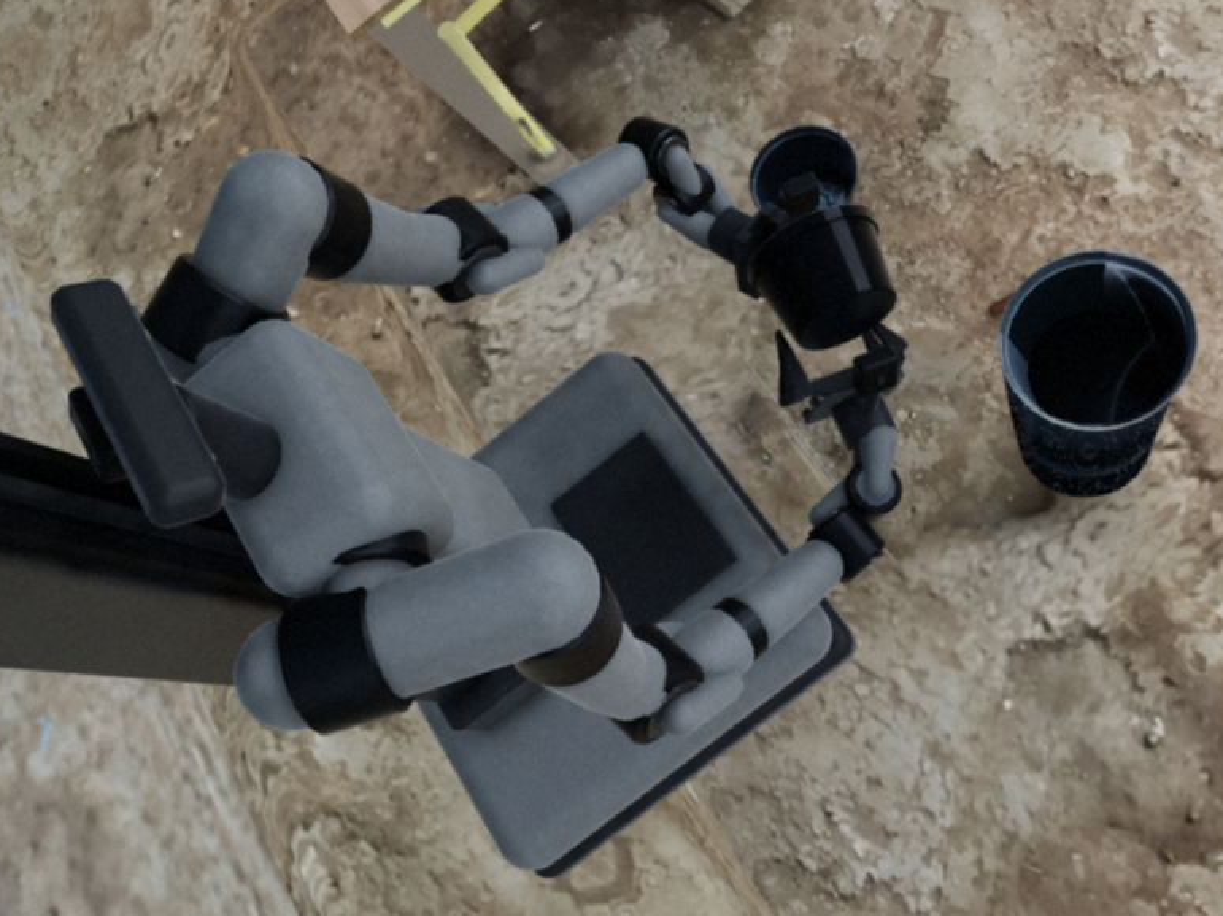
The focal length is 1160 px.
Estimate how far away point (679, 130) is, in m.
1.267
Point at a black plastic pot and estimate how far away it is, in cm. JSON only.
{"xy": [831, 275], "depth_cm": 113.5}
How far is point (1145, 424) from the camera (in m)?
0.964
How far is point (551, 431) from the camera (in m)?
1.443
